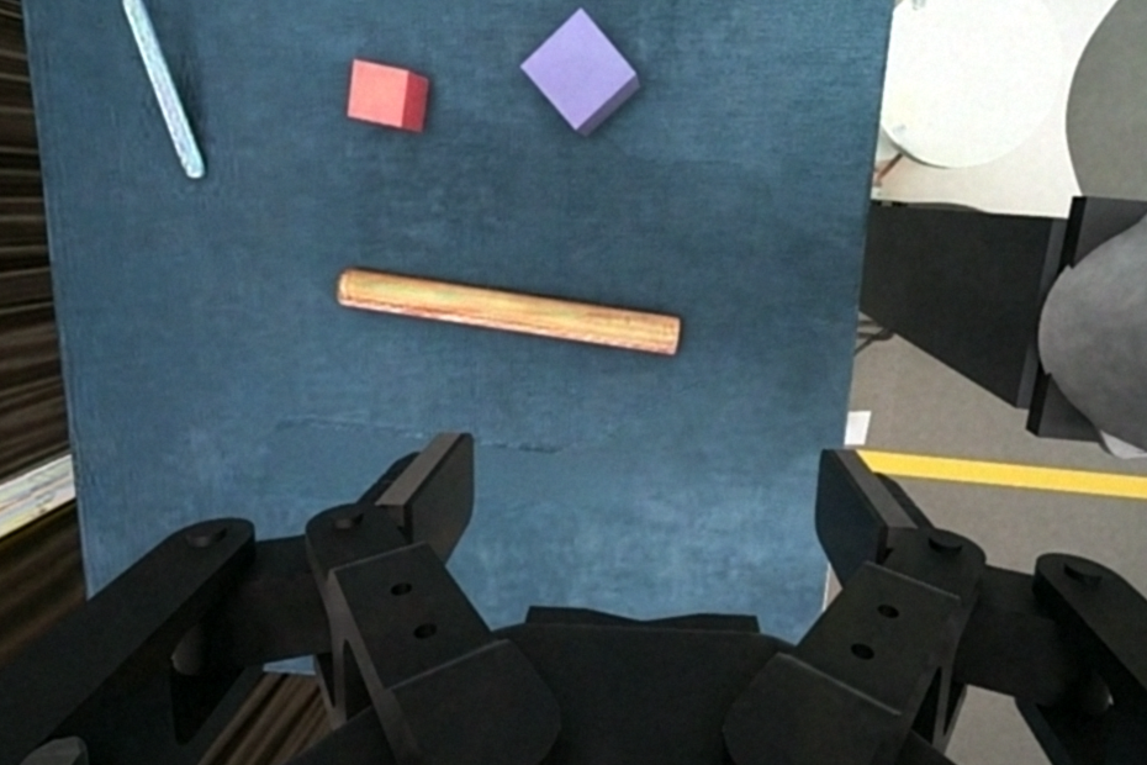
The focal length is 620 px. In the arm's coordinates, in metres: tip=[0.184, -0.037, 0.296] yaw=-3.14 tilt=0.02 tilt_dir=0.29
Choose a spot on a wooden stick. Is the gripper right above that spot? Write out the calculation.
Wooden stick: at (586, 322)
Going straight down, the gripper lands at: (659, 285)
Gap right in the image: about -0.048 m
Gap up in the image: about -0.024 m
Image right, in the arm's axes = (cos(yaw), sin(yaw)) = (cos(-3.14), sin(-3.14)) = (-1.000, -0.002)
Image up, in the arm's axes = (-sin(yaw), cos(yaw)) = (0.002, -1.000)
Move = gap right * image right + gap up * image up = -0.048 * (-1.000, -0.002) + (-0.024) * (0.002, -1.000) = (0.048, 0.024) m
New position = tip + move = (0.184, -0.037) + (0.048, 0.024) = (0.232, -0.013) m
Distance to move = sqrt(0.048^2 + 0.024^2) = 0.054 m
Lined up (within 0.02 m)? 0.054 >= 0.02, so no
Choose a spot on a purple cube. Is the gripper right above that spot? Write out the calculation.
Purple cube: at (570, 61)
Going straight down, the gripper lands at: (659, 285)
Gap right in the image: about -0.059 m
Gap up in the image: about 0.141 m
Image right, in the arm's axes = (cos(yaw), sin(yaw)) = (cos(-3.14), sin(-3.14)) = (-1.000, -0.002)
Image up, in the arm's axes = (-sin(yaw), cos(yaw)) = (0.002, -1.000)
Move = gap right * image right + gap up * image up = -0.059 * (-1.000, -0.002) + 0.141 * (0.002, -1.000) = (0.059, -0.141) m
New position = tip + move = (0.184, -0.037) + (0.059, -0.141) = (0.243, -0.178) m
Distance to move = sqrt(0.059^2 + (-0.141)^2) = 0.153 m
Lined up (within 0.02 m)? 0.153 >= 0.02, so no
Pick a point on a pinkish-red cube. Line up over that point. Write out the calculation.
Pinkish-red cube: at (400, 94)
Going straight down, the gripper lands at: (659, 285)
Gap right in the image: about -0.170 m
Gap up in the image: about 0.120 m
Image right, in the arm's axes = (cos(yaw), sin(yaw)) = (cos(-3.14), sin(-3.14)) = (-1.000, -0.002)
Image up, in the arm's axes = (-sin(yaw), cos(yaw)) = (0.002, -1.000)
Move = gap right * image right + gap up * image up = -0.170 * (-1.000, -0.002) + 0.120 * (0.002, -1.000) = (0.170, -0.120) m
New position = tip + move = (0.184, -0.037) + (0.170, -0.120) = (0.354, -0.157) m
Distance to move = sqrt(0.170^2 + (-0.120)^2) = 0.208 m
Lined up before moving (within 0.02 m)? 0.208 >= 0.02, so no
